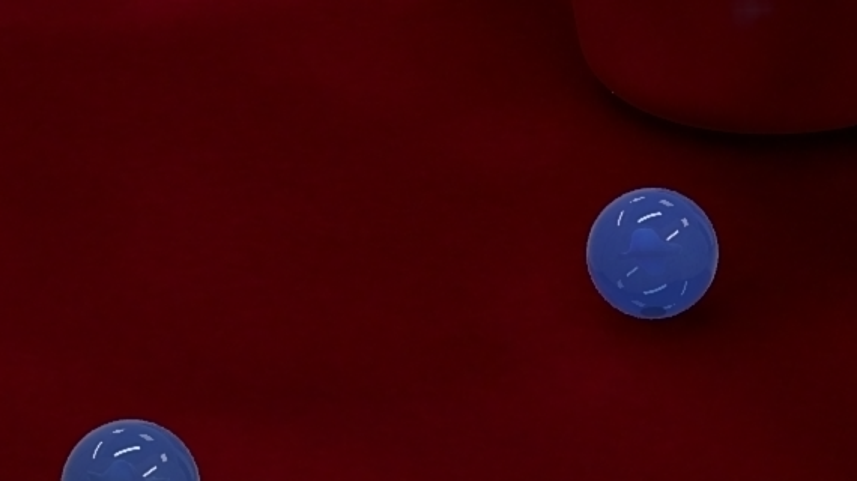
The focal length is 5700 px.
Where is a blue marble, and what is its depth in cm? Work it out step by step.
Location: (665, 263)
Opposite edges: (586, 253), (718, 253)
Apparent size = 718 - 586 = 132 px
Real size ≈ 1.4 cm
Depth = focal length × real size / apparent size = 5700 × 1.4 / 132 = 60.5 cm
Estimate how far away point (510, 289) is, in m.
0.603
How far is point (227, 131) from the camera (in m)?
0.647
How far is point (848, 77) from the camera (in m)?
0.624
